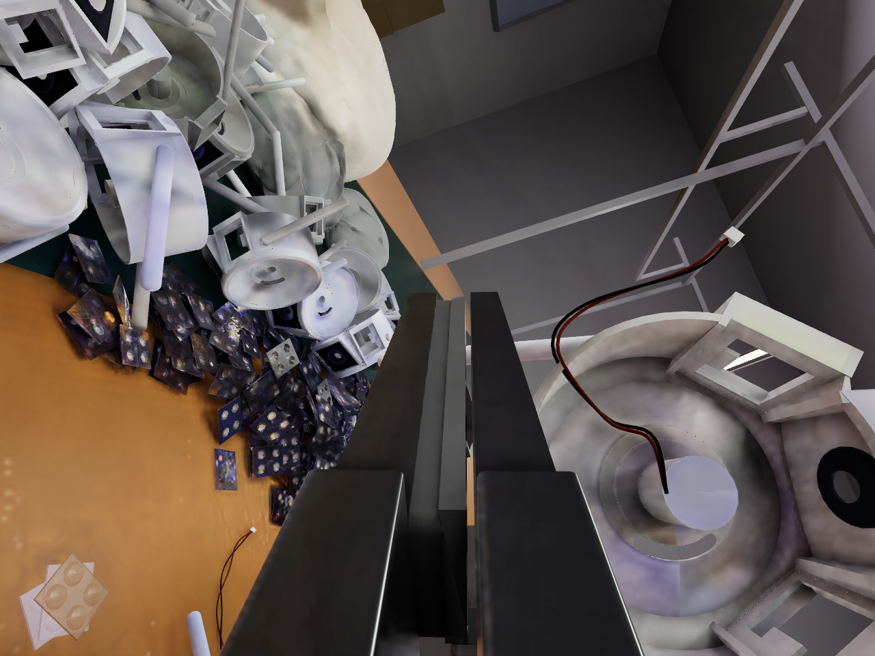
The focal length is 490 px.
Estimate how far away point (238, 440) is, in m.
0.467
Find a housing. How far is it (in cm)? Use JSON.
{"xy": [270, 238], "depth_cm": 45.1}
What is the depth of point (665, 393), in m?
0.173
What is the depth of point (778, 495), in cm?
16.1
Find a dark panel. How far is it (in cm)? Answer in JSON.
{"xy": [164, 299], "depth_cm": 40.5}
